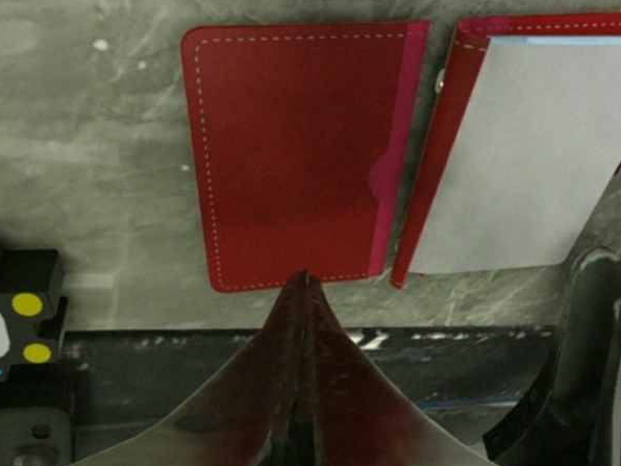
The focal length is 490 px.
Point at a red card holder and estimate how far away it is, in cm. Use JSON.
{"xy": [275, 119], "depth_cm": 14.5}
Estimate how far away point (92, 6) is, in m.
0.120
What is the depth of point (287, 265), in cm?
18.4
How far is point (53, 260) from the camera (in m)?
0.158
